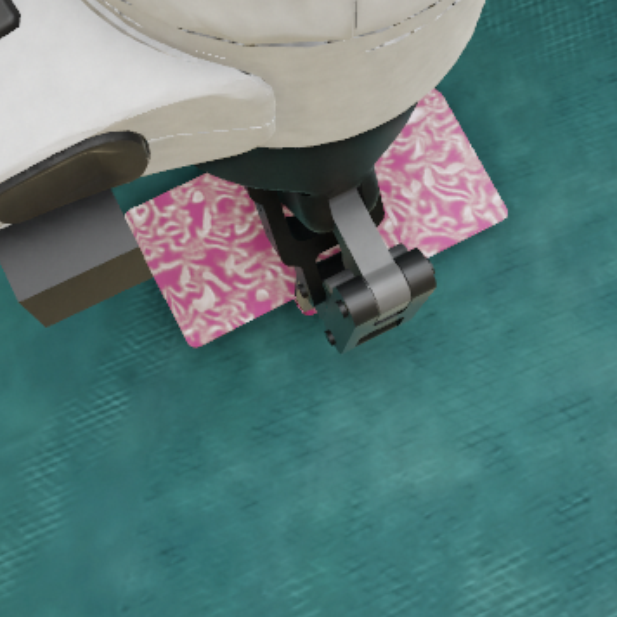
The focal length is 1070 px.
Prompt: what depth is the spot at (149, 23) at
a: 62.4 cm
b: 32.8 cm
c: 17.3 cm
Response: c

Prompt: how far between the spot at (172, 208) and the spot at (149, 23)
a: 13.5 cm
b: 22.4 cm
Response: b

Prompt: depth from camera for the spot at (186, 207)
a: 24.6 cm
b: 39.6 cm
Response: b

